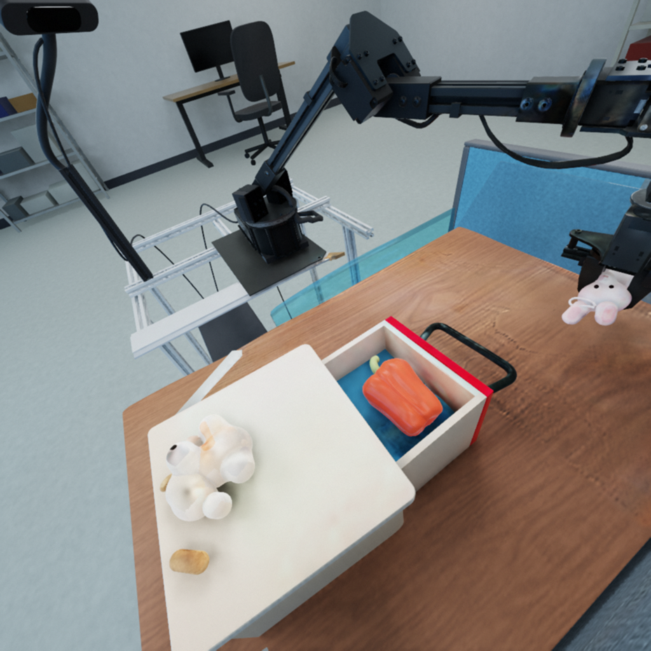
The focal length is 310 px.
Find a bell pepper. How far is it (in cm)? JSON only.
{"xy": [405, 397], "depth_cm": 23.7}
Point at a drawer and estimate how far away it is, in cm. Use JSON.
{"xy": [437, 454], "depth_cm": 23.9}
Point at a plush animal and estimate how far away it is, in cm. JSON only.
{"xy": [607, 289], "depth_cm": 29.7}
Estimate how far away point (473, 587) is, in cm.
22.1
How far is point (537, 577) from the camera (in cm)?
21.8
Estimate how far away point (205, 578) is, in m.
0.171
